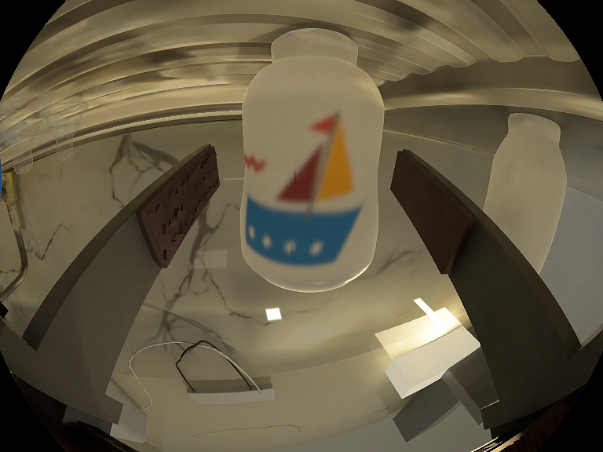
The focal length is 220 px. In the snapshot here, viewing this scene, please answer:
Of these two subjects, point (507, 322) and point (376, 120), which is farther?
point (376, 120)

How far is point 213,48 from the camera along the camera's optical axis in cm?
6.9

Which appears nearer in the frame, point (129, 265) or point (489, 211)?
point (129, 265)

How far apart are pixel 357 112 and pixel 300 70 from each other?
0.066 ft

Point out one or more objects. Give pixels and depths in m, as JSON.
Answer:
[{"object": "white printed bottle", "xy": [320, 245], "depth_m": 0.067}]

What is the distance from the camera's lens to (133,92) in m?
0.10

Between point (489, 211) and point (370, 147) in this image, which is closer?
point (370, 147)

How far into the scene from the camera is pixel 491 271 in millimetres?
38

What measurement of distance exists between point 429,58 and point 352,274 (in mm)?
96

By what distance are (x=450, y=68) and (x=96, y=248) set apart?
0.14 m

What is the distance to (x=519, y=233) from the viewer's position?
78 millimetres

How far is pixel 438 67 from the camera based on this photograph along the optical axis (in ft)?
0.24

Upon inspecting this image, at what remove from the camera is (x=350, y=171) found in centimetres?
6.3

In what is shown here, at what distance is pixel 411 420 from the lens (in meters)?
1.01

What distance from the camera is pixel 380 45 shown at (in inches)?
2.54

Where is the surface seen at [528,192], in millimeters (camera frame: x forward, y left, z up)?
(70, -114, 17)

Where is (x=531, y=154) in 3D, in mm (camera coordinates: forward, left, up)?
(66, -116, 36)

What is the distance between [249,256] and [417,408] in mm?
1677
